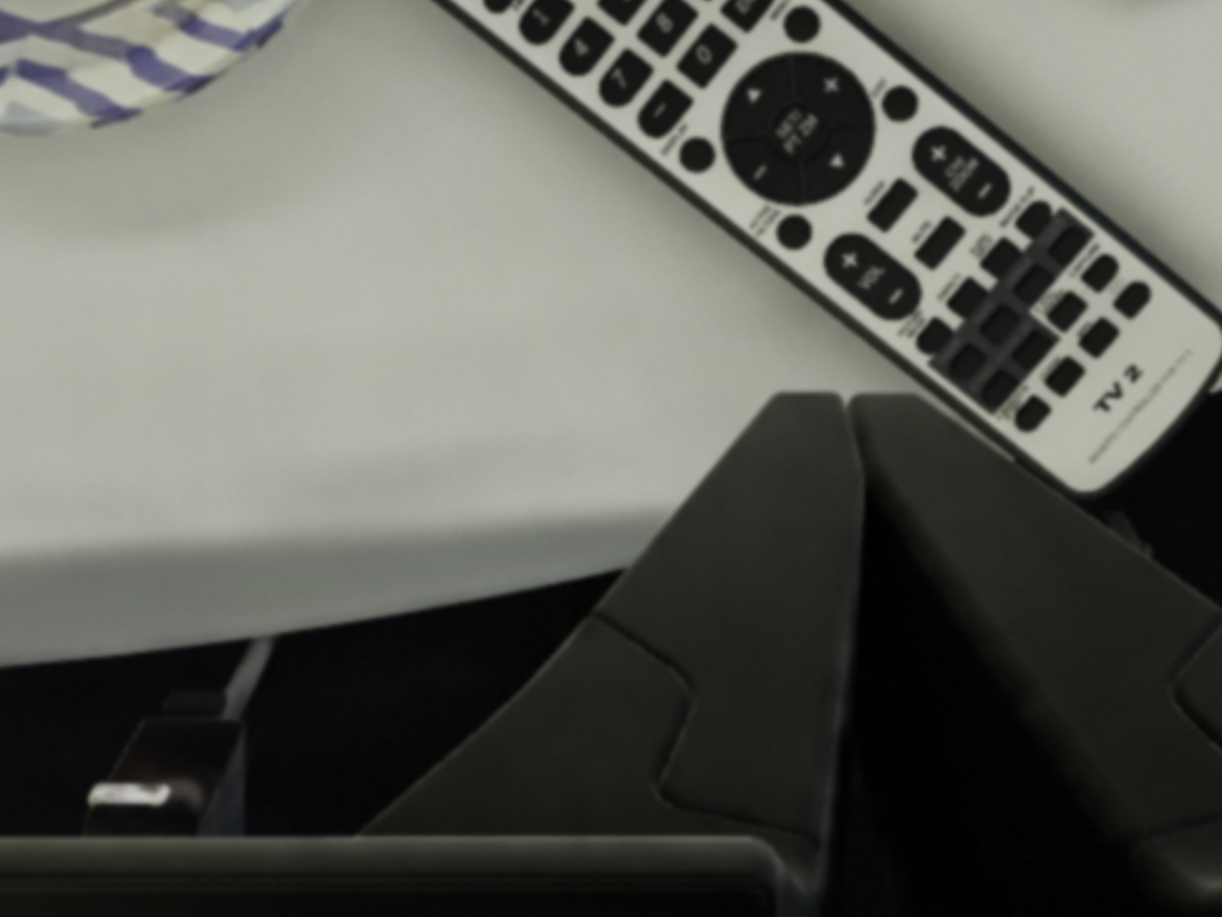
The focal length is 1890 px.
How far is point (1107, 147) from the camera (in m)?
0.396
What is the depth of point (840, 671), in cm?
7.4
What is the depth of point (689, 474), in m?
0.416
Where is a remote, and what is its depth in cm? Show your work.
Pixel: (1087, 318)
Endpoints: (712, 221), (869, 22)
Size in the image = √((869 − 712)² + (221 − 22)²) = 253 px
Actual size ≈ 4.9 cm
Depth = focal length × actual size ÷ size in the image = 1890 × 4.9 ÷ 253 = 36.6 cm
